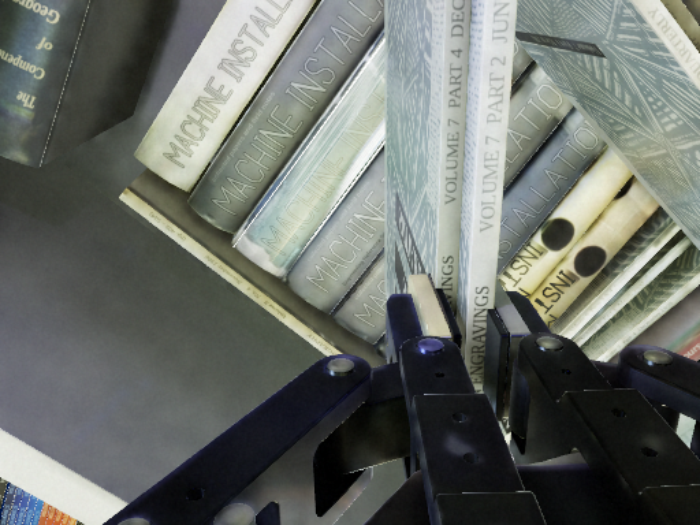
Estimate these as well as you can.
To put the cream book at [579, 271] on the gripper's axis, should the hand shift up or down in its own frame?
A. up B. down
B
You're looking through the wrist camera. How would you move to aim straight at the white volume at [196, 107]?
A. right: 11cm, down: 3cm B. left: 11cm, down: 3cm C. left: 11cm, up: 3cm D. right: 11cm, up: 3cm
C
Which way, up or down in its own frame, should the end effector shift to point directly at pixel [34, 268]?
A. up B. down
B
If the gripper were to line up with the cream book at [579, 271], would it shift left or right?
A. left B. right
B
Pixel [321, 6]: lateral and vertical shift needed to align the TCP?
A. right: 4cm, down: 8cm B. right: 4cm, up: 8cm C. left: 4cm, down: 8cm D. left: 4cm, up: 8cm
D
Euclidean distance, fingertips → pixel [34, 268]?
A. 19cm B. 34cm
B
